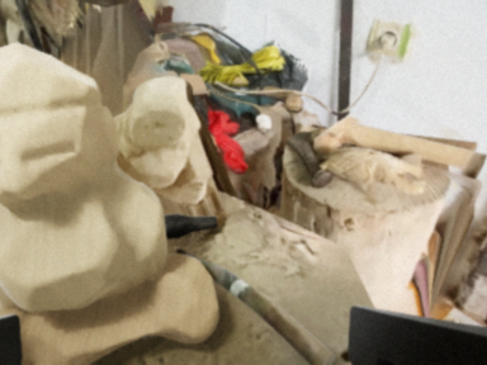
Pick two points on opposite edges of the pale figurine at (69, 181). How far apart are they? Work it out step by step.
Physical span: about 16.0 cm
Edge pixels: (44, 53), (103, 356)
Span in the image = sqrt((103 - 44)^2 + (356 - 53)^2) = 309 px
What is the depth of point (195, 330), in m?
0.204
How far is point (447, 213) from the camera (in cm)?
60.4
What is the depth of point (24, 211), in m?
0.165
